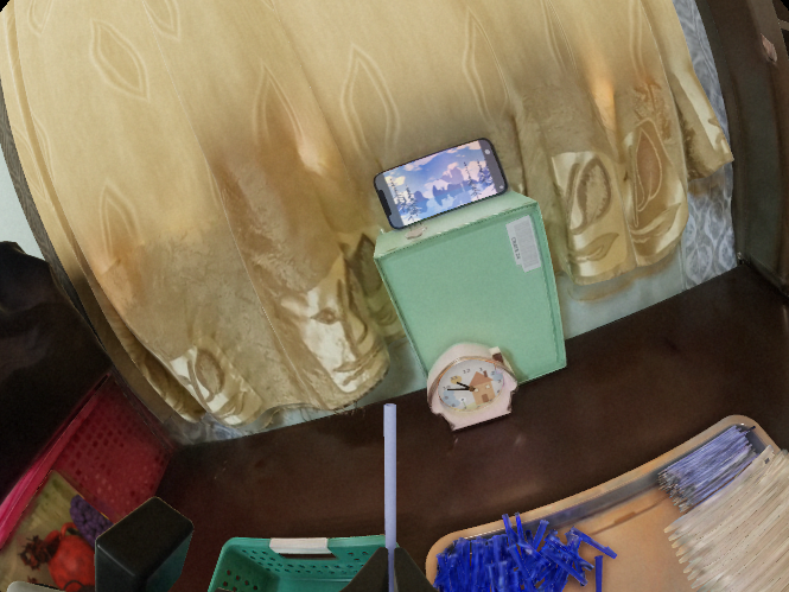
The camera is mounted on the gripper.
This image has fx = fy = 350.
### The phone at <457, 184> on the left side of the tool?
no

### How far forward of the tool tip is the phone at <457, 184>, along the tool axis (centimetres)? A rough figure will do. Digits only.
33

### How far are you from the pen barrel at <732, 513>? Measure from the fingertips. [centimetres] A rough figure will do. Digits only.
32

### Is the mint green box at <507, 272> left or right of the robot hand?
right

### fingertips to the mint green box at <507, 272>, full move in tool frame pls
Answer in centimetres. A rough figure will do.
right 13 / up 13 / forward 31

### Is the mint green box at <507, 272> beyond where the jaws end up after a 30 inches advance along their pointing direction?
no

